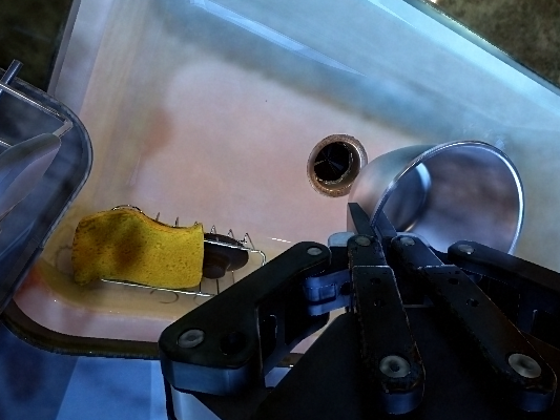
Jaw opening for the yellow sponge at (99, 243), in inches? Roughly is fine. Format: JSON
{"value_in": 3}
